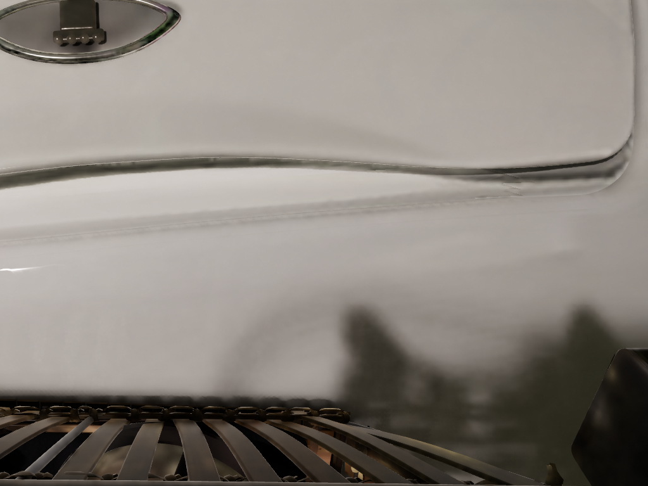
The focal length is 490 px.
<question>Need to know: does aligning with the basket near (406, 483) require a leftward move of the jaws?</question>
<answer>No</answer>
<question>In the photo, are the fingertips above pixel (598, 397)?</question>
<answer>Yes</answer>
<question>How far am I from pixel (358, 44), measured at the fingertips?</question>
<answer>195 mm</answer>
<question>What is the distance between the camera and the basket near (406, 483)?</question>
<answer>135 mm</answer>
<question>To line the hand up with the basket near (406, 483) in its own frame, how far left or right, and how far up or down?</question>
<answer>Right by 36 mm, then down by 72 mm</answer>
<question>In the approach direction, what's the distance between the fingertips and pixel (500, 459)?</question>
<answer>103 mm</answer>
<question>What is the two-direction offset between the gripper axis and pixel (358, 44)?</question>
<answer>Right by 42 mm, then up by 19 mm</answer>
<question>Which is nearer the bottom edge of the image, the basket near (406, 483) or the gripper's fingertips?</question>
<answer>The basket near (406, 483)</answer>
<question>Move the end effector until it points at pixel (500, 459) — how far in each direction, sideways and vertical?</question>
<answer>Right by 119 mm, then down by 168 mm</answer>
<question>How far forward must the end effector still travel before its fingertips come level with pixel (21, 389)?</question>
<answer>98 mm</answer>
